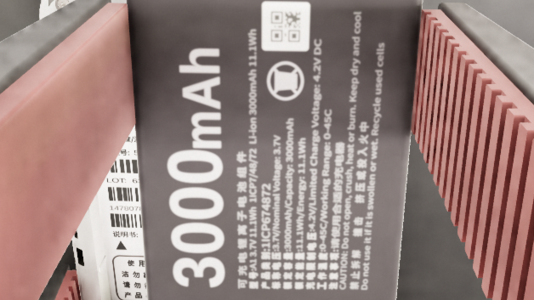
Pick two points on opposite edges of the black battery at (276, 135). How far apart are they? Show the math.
Actual size ≈ 4.8 cm
Edge pixels: (135, 134), (410, 137)
Size in pixels = √((410 - 135)² + (137 - 134)²) = 275 px
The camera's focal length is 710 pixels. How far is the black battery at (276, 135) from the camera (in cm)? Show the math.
Distance from the camera = focal length · actual size / size in pixels = 710 · 4.8 / 275 = 12.4 cm
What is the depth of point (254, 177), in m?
0.128
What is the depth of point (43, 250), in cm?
7.7
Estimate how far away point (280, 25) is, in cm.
11.7
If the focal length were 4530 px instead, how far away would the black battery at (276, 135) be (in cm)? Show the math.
Distance from the camera = focal length · actual size / size in pixels = 4530 · 4.8 / 275 = 79.1 cm
